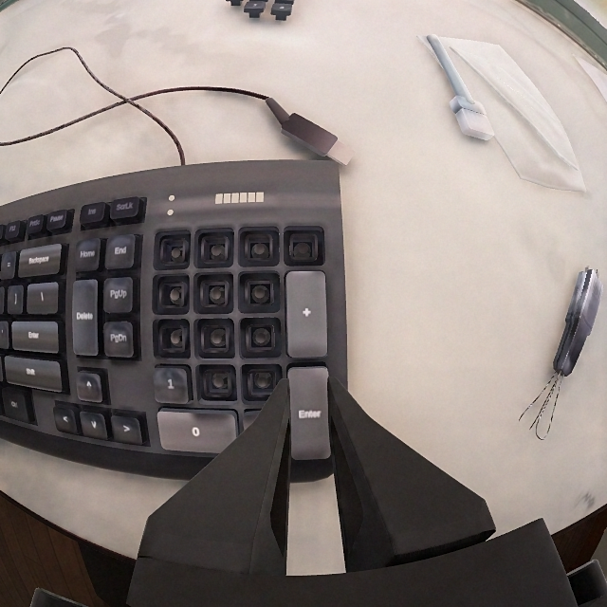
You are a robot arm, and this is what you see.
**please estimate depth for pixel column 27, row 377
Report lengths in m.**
0.104

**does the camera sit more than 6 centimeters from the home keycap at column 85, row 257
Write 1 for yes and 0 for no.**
1

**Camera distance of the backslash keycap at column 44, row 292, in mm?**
107

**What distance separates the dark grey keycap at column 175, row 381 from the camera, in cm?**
11.2

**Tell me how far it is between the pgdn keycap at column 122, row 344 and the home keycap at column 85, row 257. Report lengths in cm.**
4.5

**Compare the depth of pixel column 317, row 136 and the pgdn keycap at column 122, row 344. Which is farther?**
pixel column 317, row 136

